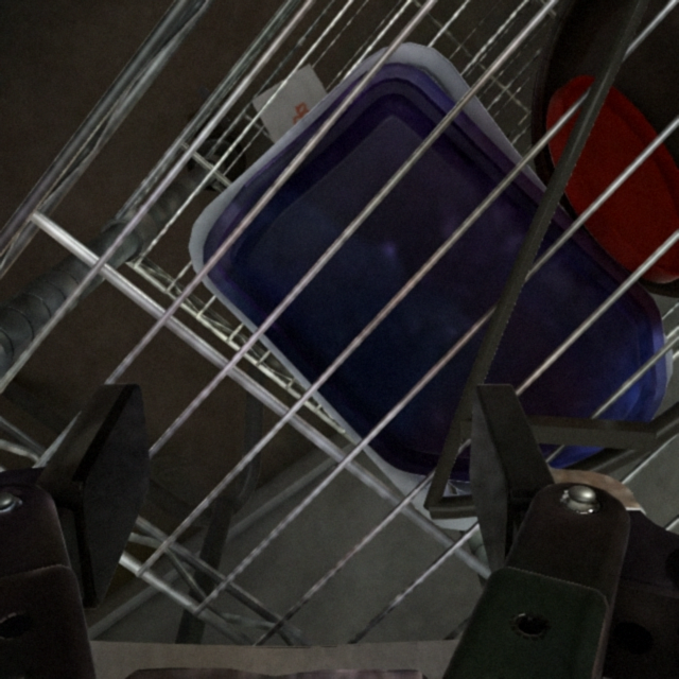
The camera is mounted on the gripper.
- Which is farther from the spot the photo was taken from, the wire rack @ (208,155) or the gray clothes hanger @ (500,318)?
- the wire rack
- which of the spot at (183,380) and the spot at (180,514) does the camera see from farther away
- the spot at (183,380)
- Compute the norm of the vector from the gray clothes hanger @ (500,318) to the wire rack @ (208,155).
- about 789mm
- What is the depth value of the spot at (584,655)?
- about 71mm
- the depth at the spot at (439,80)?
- about 448mm
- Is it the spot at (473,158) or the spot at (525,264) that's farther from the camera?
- the spot at (473,158)
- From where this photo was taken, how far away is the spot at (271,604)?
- about 1087mm
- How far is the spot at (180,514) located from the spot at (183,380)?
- about 287mm
